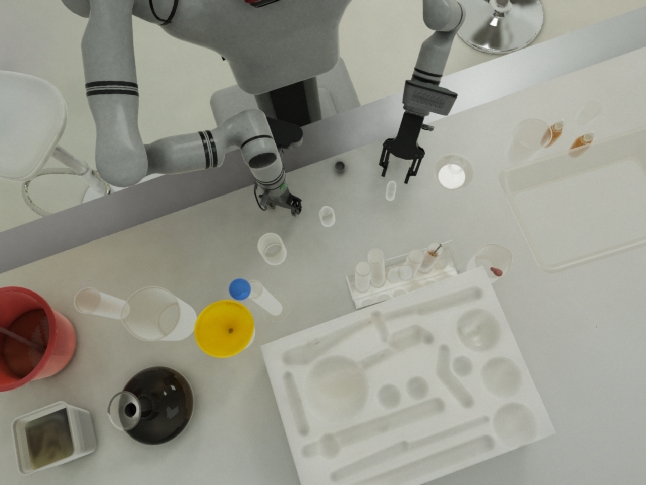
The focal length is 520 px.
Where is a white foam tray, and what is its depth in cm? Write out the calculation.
Pixel: (371, 380)
Edges: (286, 434), (519, 350)
Size in pixels = √((519 − 286)² + (434 − 350)²) = 248 px
True size ≈ 44.5 cm
Distance from the camera = focal length × true size / size in pixels = 520 × 44.5 / 248 = 93.3 cm
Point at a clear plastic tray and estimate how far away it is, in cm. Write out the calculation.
Pixel: (565, 199)
Edges: (570, 148), (604, 258)
Size in pixels = √((604 − 570)² + (258 − 148)²) = 115 px
True size ≈ 23.7 cm
Distance from the camera = focal length × true size / size in pixels = 520 × 23.7 / 115 = 107.2 cm
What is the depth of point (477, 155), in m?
1.192
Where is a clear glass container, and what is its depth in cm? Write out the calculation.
Pixel: (444, 178)
Edges: (433, 172), (474, 172)
Size in pixels = 474 − 433 = 41 px
True size ≈ 8.9 cm
Distance from the camera = focal length × true size / size in pixels = 520 × 8.9 / 41 = 112.9 cm
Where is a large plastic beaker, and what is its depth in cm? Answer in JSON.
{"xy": [167, 323], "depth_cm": 113.7}
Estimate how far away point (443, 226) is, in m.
1.154
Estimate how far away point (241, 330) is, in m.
1.019
